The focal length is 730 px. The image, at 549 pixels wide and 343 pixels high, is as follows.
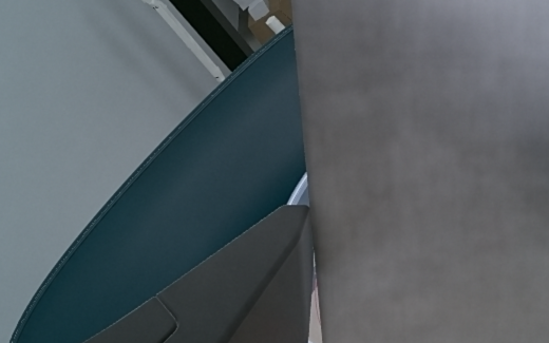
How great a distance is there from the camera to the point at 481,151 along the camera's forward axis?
0.098m

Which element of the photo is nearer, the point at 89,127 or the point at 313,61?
the point at 313,61

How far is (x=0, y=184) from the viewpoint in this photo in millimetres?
1232

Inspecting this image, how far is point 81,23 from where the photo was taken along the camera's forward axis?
64.56 inches

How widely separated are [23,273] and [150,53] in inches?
31.62

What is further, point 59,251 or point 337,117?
point 59,251

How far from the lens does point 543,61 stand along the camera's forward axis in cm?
9.1

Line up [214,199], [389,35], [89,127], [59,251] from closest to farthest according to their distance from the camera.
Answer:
[389,35] < [214,199] < [59,251] < [89,127]

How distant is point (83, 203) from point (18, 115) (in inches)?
7.52

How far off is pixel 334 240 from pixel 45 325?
1.526 feet

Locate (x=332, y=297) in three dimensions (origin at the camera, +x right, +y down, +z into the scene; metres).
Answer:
(0.009, 0.019, 0.111)

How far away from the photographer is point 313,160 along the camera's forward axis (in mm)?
102

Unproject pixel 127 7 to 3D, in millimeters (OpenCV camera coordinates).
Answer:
(-358, -403, 1848)

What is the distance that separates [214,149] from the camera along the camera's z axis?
577 mm

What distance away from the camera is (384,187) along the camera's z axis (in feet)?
0.335

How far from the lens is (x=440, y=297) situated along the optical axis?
0.109 meters

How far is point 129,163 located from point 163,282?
1.032 m

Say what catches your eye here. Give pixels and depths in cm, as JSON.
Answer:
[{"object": "silver metal plate", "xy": [489, 140], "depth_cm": 9.7}]
